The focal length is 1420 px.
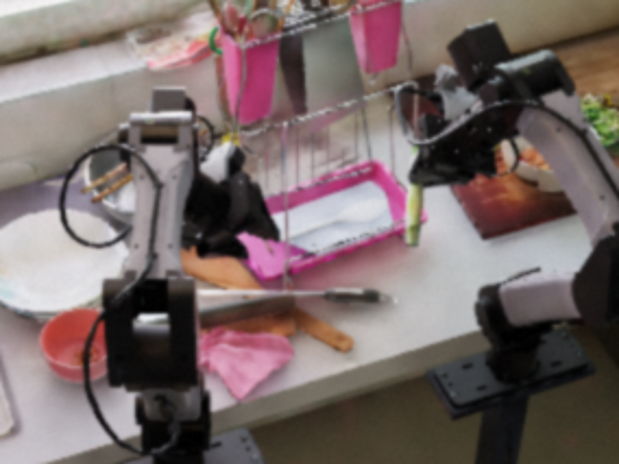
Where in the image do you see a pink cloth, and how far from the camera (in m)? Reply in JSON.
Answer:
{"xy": [238, 351], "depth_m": 1.885}

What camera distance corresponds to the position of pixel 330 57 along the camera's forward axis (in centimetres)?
188.7

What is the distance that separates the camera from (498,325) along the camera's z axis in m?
1.785

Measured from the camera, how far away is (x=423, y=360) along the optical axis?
1933mm

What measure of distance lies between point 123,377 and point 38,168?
0.802m

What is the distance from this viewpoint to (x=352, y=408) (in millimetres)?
2807

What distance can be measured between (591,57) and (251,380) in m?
0.881

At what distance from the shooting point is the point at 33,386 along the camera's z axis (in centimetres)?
185.7

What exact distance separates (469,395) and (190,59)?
0.659m

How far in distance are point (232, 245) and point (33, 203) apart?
0.506m

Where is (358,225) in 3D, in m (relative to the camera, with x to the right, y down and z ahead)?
(0.070, -0.009, 2.026)

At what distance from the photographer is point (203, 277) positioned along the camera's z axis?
199.6 centimetres

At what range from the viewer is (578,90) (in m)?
2.296

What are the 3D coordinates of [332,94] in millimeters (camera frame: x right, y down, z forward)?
(31, -186, 1936)

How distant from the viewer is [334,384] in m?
1.890
